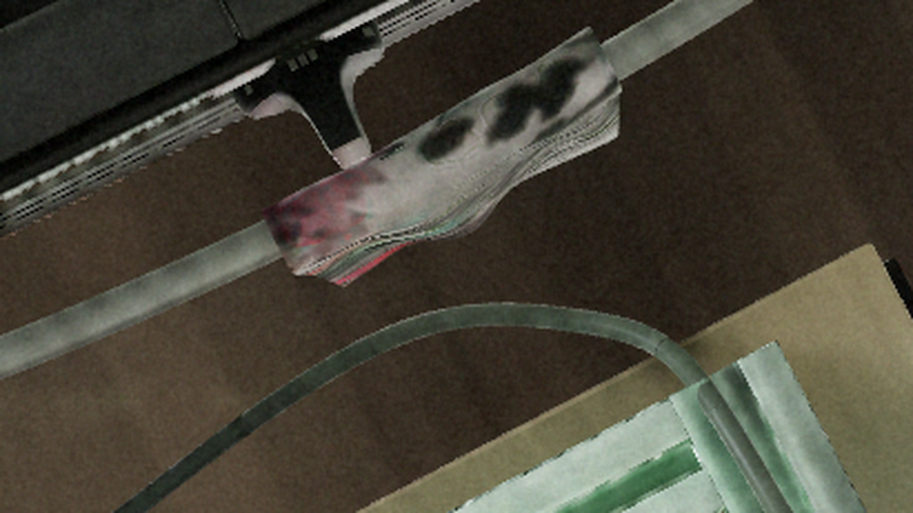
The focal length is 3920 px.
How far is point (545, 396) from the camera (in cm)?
208.1
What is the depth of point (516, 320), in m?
1.261
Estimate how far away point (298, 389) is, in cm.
133.6
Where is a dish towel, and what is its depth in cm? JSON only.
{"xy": [500, 149], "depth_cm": 131.3}
